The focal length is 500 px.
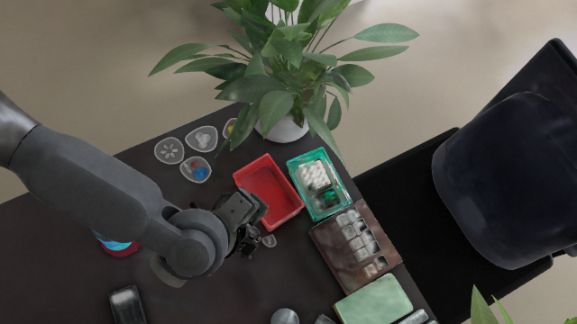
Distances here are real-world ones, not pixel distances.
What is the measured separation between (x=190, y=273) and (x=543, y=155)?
0.825 metres

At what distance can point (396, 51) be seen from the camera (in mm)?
947

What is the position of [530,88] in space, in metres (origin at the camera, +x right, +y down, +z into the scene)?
(0.588, -0.178, 1.204)

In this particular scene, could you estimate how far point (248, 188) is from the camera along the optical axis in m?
1.102

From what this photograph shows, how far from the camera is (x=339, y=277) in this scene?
3.343 feet

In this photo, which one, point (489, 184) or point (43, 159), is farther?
point (489, 184)

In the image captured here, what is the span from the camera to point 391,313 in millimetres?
994

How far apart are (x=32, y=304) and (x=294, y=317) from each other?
0.520m

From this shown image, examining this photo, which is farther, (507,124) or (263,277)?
(507,124)

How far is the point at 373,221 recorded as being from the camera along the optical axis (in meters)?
1.063

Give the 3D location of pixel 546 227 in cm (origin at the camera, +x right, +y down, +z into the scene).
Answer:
(57.3, 14.5, 109.9)

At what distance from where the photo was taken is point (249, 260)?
1.049 meters

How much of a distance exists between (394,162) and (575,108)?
48.2 centimetres

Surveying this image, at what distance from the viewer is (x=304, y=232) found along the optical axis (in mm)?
1081

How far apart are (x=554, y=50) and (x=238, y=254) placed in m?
0.824

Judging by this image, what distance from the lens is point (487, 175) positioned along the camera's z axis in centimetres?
117.3

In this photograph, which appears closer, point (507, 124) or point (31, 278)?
point (31, 278)
